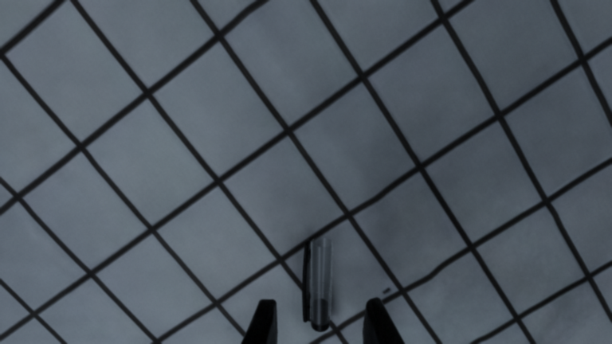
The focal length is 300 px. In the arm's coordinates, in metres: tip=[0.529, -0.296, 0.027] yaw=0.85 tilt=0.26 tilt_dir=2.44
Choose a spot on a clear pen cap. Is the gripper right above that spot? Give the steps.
Clear pen cap: pixel (320, 278)
Spot straight below the gripper: (318, 294)
Error right in the image ≈ 0.001 m
Error up in the image ≈ 0.008 m
Image right, in the arm's axes = (cos(yaw), sin(yaw)) = (cos(0.85), sin(0.85)) = (0.660, 0.751)
Image up, in the arm's axes = (-sin(yaw), cos(yaw)) = (-0.751, 0.660)
Move = error right × image right + error up × image up = 0.001 × (0.660, 0.751) + 0.008 × (-0.751, 0.660) = (-0.005, 0.006) m
Goal = tip + move = (0.529, -0.296) + (-0.005, 0.006) = (0.524, -0.290) m
Length of the move = √((-0.005)² + 0.006²) = 0.008 m
Lined up (within 0.02 m)? 0.008 < 0.02, so yes
